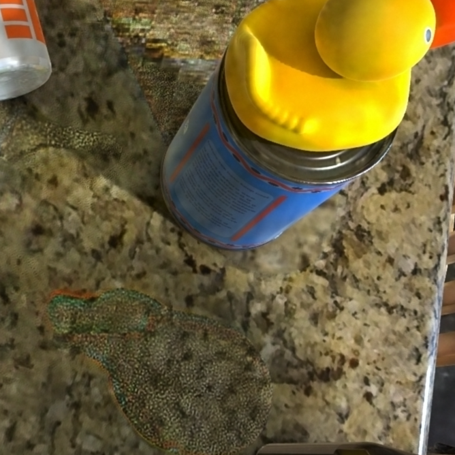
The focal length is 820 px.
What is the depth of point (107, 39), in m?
0.440
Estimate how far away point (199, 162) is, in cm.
35.8
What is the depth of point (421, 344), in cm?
42.5
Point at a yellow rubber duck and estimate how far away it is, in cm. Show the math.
Position in the image: (351, 86)
Endpoints: (228, 91), (453, 41)
Apparent span = sqrt((453 - 228)**2 + (91 - 41)**2) = 230 px
Real span ~ 7.8 cm
Depth = focal length * real span / apparent span = 820 * 7.8 / 230 = 27.8 cm
